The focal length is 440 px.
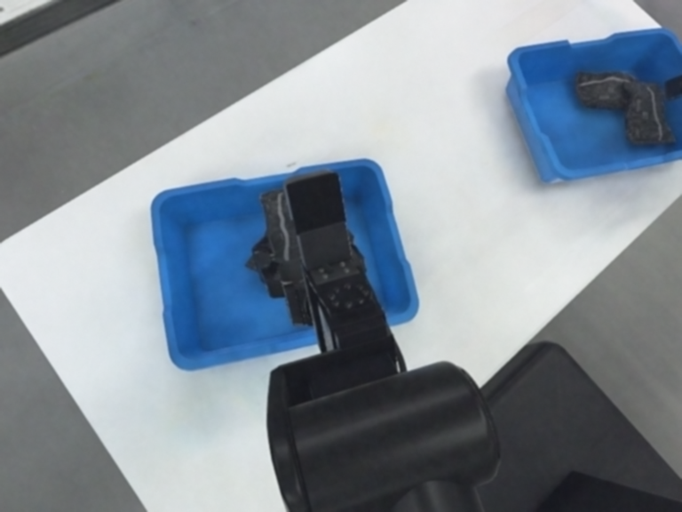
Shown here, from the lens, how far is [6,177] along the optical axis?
1.413 m

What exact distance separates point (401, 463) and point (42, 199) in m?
1.550

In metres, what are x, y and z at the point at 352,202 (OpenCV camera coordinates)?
(0.019, -0.084, 0.696)

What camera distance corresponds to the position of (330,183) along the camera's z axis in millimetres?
346

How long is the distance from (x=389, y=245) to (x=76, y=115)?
1.379m

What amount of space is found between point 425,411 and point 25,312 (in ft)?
1.942

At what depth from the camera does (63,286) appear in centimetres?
61.6

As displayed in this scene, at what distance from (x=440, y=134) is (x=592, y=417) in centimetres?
86.7

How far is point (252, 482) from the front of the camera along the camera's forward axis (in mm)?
572

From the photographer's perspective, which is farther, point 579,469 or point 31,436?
point 31,436

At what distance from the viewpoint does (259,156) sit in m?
0.705

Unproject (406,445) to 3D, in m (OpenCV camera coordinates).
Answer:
(0.035, 0.102, 0.238)

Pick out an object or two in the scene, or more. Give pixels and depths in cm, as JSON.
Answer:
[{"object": "black packet", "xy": [594, 93], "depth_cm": 77.6}]

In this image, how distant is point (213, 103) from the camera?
1568 millimetres

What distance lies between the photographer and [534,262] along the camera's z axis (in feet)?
2.305

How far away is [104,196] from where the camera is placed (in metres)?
0.659

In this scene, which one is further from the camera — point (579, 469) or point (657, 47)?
point (579, 469)

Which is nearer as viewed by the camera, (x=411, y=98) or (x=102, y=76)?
(x=411, y=98)
